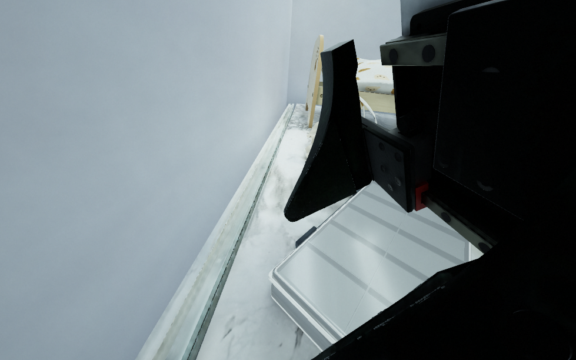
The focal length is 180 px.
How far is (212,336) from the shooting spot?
125 millimetres

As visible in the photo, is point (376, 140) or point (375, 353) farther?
point (376, 140)

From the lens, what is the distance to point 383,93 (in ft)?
1.867

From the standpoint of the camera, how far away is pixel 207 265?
18.7 centimetres

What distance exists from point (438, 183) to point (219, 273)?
189 mm

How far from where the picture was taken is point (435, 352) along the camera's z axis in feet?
0.132

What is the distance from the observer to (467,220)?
3.43 inches

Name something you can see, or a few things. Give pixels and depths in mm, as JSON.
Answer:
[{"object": "wooden pet bed", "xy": [313, 97], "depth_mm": 562}]

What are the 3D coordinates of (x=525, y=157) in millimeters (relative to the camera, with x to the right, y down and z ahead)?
(56, -5, 43)

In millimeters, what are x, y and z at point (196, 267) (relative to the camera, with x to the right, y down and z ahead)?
(-89, 84, 175)

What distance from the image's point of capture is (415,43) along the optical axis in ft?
0.229

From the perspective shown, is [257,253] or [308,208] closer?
[308,208]

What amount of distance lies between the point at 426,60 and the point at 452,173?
43mm

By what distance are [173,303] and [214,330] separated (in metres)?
0.045

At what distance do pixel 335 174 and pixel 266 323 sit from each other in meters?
0.122

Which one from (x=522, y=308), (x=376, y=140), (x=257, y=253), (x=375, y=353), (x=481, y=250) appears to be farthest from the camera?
(x=257, y=253)

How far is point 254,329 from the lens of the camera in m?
0.131

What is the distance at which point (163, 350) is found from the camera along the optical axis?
130mm
